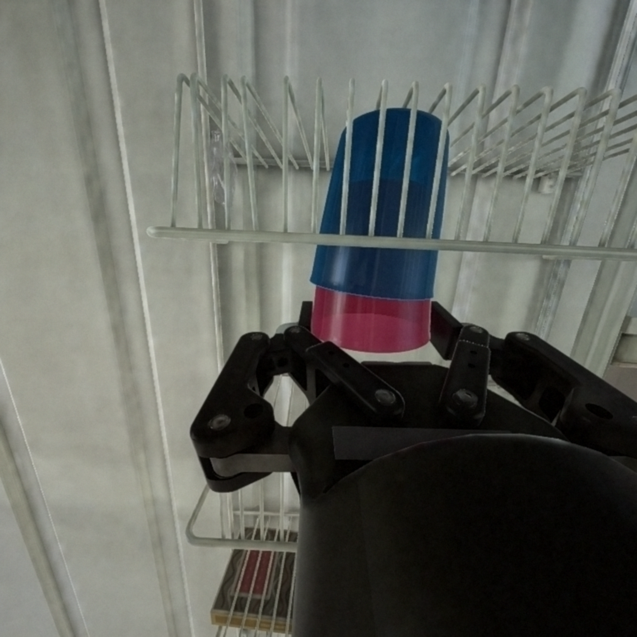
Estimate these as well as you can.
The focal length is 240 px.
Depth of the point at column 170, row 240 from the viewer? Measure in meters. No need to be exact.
0.23 m

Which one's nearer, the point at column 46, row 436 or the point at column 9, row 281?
the point at column 9, row 281

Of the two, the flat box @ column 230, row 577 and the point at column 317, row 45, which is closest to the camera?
the point at column 317, row 45

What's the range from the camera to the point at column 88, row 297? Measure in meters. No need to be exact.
0.25 m

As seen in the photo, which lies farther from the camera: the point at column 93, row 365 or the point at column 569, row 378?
the point at column 93, row 365

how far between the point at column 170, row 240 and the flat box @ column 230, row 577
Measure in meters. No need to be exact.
0.34 m

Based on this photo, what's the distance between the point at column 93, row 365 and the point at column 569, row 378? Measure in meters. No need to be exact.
0.39 m

